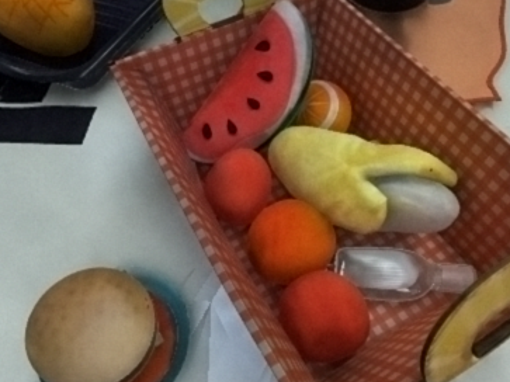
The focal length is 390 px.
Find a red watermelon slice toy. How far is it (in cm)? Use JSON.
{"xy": [214, 131], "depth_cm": 29.0}
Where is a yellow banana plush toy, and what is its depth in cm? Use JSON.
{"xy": [347, 186], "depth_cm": 24.2}
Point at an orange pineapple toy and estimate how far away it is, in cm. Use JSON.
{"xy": [38, 17], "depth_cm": 35.7}
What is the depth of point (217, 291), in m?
0.283
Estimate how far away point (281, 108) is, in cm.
28.3
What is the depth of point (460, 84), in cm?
37.6
